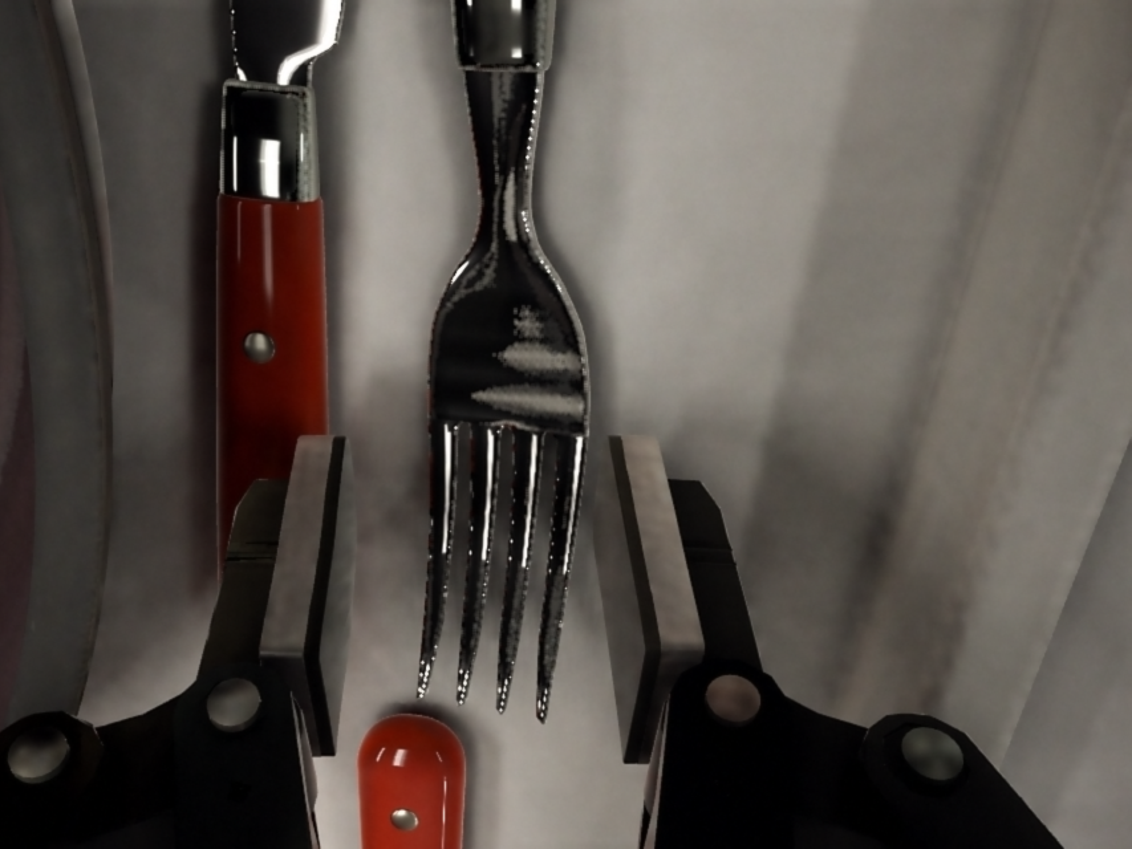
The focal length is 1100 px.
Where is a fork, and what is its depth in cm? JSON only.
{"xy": [503, 340], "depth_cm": 15.3}
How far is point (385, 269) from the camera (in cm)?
15.5
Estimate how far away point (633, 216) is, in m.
0.146
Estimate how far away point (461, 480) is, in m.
0.168
